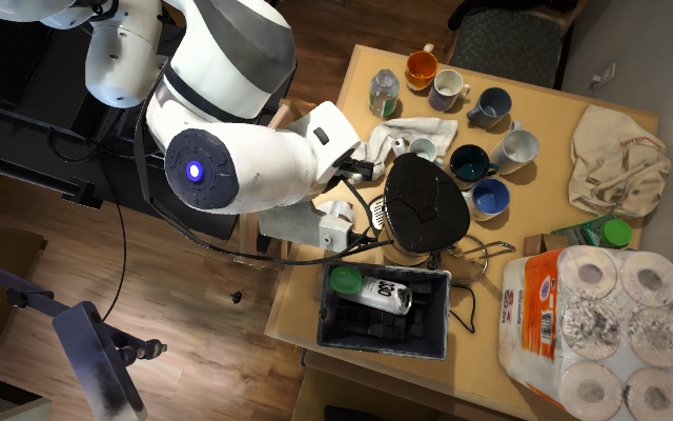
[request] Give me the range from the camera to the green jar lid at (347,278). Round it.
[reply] 68 cm
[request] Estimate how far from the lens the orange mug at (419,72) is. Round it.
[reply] 110 cm
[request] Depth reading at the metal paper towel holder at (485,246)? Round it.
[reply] 77 cm
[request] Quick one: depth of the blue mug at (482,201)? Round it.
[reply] 102 cm
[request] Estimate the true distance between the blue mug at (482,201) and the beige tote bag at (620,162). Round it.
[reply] 35 cm
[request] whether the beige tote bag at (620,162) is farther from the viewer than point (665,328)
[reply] yep
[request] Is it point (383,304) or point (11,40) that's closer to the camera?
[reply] point (383,304)
